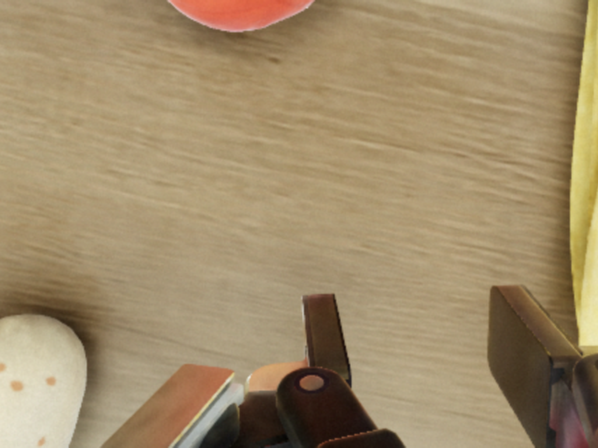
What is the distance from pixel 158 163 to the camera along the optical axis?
21.9 cm

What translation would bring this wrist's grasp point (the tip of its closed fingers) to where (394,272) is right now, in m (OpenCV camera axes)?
(0.005, -0.008, 0.063)

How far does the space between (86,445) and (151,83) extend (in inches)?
4.99

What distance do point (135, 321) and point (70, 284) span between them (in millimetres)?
23

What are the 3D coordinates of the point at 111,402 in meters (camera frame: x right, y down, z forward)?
(-0.063, 0.060, 0.244)

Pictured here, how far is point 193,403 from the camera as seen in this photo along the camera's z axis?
0.360ft

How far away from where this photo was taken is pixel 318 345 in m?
0.140

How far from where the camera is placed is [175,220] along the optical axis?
225mm

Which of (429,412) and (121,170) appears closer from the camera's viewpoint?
(121,170)

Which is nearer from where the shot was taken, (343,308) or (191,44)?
(191,44)

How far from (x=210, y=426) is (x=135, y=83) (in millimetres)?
129

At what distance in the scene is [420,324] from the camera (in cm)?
23.9

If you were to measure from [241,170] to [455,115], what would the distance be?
0.066 metres

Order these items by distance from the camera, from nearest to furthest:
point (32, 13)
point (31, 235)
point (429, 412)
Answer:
point (32, 13), point (31, 235), point (429, 412)

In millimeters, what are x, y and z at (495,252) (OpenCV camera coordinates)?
(62, 9, 233)

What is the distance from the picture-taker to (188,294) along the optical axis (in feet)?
0.764

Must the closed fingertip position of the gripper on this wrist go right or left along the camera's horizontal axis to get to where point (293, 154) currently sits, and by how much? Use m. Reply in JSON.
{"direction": "left", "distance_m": 0.028}

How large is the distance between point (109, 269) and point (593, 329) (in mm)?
150

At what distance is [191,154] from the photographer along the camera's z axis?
219 mm

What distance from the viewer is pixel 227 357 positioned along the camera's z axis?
241 mm

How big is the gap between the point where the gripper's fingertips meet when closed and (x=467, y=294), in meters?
0.072

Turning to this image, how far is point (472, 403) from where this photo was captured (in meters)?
0.250

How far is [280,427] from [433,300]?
127mm

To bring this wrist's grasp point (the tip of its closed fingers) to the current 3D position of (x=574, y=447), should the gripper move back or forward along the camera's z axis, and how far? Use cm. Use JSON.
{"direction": "back", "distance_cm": 4.3}

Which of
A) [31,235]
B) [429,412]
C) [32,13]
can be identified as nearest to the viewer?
[32,13]

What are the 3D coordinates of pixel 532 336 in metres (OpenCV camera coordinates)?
(0.045, 0.022, 0.140)
